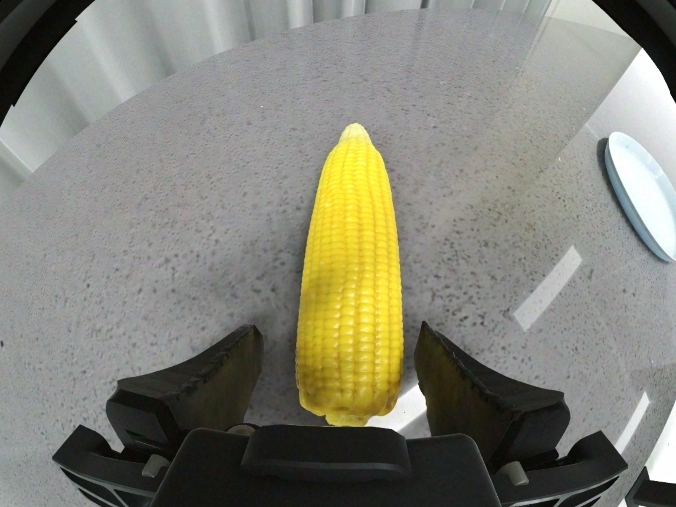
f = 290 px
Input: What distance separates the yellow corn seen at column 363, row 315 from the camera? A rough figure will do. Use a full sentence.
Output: The depth of the yellow corn seen at column 363, row 315 is 11 cm.
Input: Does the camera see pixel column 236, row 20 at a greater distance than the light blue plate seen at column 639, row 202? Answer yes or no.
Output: Yes.
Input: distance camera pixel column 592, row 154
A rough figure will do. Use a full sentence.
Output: The range from the camera to pixel column 592, row 154 is 22 cm.
